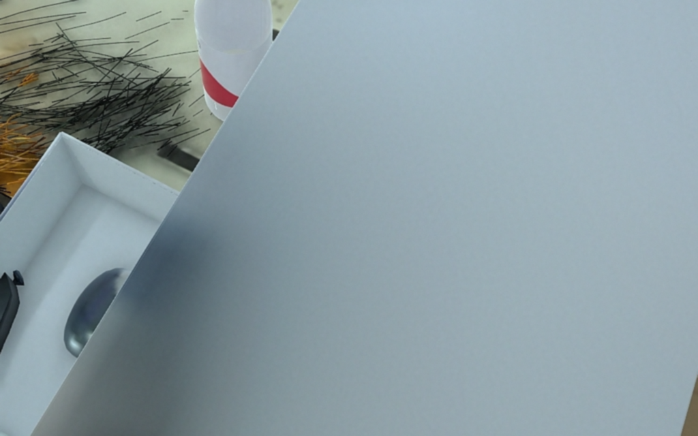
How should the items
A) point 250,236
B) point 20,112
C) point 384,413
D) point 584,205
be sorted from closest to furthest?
point 384,413
point 250,236
point 584,205
point 20,112

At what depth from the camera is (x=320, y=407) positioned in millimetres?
426

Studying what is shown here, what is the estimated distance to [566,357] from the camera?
0.451 meters

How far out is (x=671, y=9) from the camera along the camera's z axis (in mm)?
555

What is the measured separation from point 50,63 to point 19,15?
65 mm

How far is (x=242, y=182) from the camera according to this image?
471mm

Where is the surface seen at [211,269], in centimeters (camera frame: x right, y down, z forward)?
(-7.9, 3.0, 44.9)

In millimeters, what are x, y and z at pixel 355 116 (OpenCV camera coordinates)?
(4, -65, 496)

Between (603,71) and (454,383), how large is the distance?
241 millimetres

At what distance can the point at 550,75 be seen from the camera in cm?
52.3

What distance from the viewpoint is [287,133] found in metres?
0.487

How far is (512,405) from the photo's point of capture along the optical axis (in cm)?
43.7

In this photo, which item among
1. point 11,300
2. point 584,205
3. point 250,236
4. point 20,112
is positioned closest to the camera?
point 250,236

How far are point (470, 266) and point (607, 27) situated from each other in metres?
0.209

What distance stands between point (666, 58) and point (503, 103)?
0.416 ft

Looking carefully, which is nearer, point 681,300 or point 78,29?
point 681,300

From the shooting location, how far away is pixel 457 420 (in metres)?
0.431

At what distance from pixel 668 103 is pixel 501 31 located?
4.82 inches

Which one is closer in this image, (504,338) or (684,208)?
(504,338)

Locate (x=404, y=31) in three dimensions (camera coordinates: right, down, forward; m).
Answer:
(0.037, -0.126, 0.524)

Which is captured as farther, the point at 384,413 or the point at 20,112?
the point at 20,112

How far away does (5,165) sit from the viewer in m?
0.679

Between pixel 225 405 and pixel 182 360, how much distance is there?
0.035 metres
